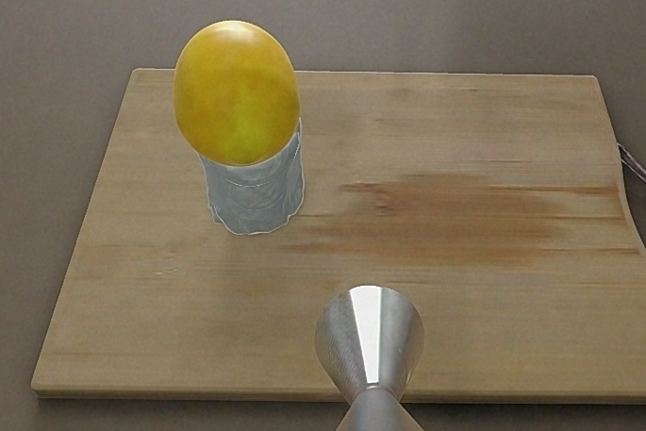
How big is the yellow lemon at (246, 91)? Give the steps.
Actual size ≈ 6.1 cm
Opposite edges: (173, 102), (297, 84)
Apparent size = sqrt((297 - 173)^2 + (102 - 84)^2) = 125 px
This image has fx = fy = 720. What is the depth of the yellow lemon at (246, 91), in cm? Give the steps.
Distance = focal length * actual size / apparent size = 720 * 6.1 / 125 = 35.1 cm
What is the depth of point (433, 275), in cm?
40.3
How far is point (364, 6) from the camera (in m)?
0.589
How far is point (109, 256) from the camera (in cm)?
40.8
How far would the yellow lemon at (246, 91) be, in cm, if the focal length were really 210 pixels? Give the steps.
Distance = focal length * actual size / apparent size = 210 * 6.1 / 125 = 10.2 cm
